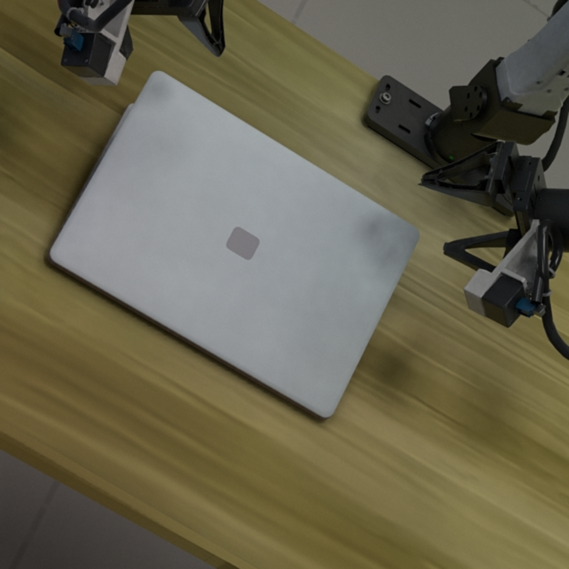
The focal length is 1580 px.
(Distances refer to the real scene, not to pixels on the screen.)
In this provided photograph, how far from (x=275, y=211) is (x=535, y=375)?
13.43 inches

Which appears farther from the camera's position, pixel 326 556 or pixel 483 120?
pixel 483 120

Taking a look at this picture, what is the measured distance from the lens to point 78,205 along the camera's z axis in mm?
1425

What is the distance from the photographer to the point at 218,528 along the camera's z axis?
138.1cm

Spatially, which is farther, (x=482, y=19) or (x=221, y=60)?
(x=482, y=19)

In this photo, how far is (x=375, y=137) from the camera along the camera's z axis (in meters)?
1.667

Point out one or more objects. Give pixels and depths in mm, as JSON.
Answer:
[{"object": "silver laptop", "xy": [307, 312], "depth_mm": 1476}]

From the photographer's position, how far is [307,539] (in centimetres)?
141.6

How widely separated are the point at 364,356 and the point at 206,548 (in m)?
0.272

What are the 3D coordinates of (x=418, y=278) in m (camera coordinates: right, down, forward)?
(0.137, -0.006, 1.608)

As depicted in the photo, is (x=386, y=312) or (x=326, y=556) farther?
(x=386, y=312)

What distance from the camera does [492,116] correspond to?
5.104ft

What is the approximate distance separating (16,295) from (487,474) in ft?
1.610

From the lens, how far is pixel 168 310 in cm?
143.4

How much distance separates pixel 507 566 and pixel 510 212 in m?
0.395

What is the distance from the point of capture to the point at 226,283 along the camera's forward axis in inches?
57.31

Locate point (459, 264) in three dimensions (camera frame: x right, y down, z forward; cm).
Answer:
(18.2, -2.1, 164.1)

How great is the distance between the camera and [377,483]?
4.842 ft
